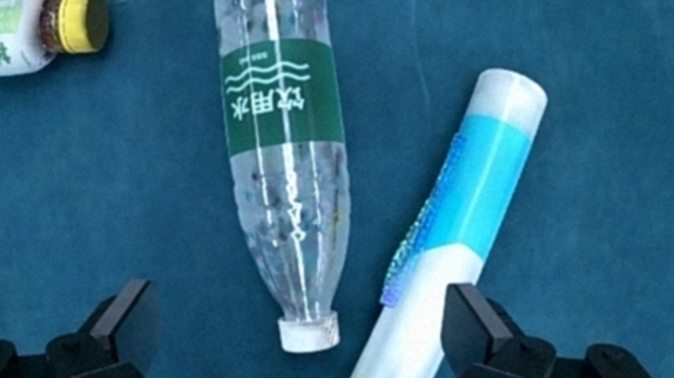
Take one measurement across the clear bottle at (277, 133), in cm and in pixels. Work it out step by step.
True size: about 6.2 cm
Endpoints: (227, 139), (343, 126)
Size in the image = sqrt((343 - 227)^2 + (139 - 126)^2) = 117 px
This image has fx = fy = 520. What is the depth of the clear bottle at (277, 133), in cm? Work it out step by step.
Distance = focal length * true size / size in the image = 520 * 6.2 / 117 = 27.6 cm
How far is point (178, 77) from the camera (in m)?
0.316
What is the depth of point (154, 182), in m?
0.313
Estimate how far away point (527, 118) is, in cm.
27.9
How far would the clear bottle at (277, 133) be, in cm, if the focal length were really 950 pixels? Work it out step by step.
Distance = focal length * true size / size in the image = 950 * 6.2 / 117 = 50.3 cm
